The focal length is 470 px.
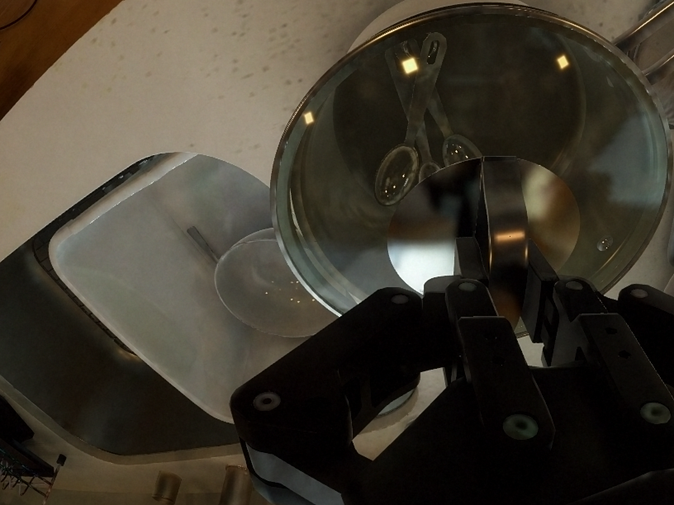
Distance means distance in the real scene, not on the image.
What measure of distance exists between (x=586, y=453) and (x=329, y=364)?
53 mm

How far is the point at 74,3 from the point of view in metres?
1.105

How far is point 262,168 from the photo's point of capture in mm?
329

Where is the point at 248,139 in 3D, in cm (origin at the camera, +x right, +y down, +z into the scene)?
(-6.2, -7.6, 31.5)

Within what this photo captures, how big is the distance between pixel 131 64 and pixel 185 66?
4.2cm

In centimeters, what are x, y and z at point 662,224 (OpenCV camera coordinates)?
(25.7, -2.0, 31.3)

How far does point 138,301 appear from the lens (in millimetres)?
567

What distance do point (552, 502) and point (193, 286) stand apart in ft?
2.094

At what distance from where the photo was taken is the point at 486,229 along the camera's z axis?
6.36 inches

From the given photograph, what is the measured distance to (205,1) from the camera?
25.6cm

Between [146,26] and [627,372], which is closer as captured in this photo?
[627,372]

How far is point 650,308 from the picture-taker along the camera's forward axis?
0.103 meters

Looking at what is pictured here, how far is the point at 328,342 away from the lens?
0.339 feet

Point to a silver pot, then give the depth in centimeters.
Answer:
[631,40], 15.2 centimeters

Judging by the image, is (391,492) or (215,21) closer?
(391,492)

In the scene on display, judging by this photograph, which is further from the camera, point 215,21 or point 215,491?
point 215,491

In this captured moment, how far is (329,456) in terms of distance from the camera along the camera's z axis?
8.2 cm

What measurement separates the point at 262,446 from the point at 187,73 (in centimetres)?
27.0
